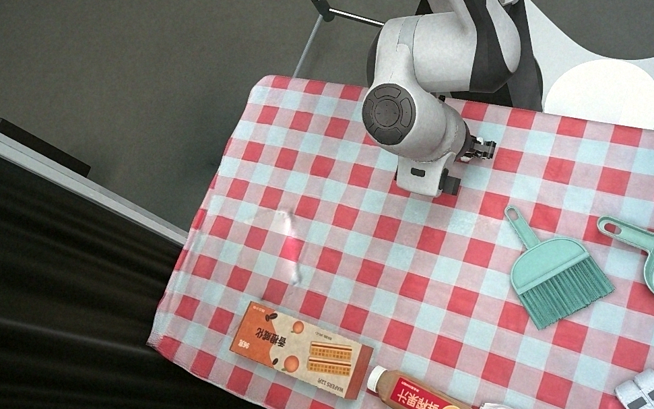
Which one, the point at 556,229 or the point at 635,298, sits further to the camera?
the point at 556,229

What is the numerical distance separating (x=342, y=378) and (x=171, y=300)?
40.5cm

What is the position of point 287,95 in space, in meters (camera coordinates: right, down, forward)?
(-0.079, -0.218, 1.223)

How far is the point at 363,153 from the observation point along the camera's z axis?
3.642ft

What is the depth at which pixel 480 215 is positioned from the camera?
0.985 m

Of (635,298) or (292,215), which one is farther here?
(292,215)

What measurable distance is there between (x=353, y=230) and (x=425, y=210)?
13.0cm

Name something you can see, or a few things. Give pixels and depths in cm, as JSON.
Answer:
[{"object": "brown juice bottle", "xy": [401, 397], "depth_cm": 89.0}, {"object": "green brush", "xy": [566, 289], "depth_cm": 88.7}, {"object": "long white holder", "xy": [647, 383], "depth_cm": 79.8}, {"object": "orange snack box", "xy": [337, 353], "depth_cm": 94.2}]

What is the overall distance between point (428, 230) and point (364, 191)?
14.0cm

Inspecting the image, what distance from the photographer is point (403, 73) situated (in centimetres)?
72.1

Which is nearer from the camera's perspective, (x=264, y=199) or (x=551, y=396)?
(x=551, y=396)

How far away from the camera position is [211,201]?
1207mm

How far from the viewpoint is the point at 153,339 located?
44.46 inches

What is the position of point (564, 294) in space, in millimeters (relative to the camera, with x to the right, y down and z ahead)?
(345, 131, 886)

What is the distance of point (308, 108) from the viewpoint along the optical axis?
119.2 centimetres

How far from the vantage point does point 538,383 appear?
867 millimetres

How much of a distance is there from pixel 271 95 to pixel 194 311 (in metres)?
0.453

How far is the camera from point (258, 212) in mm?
1153
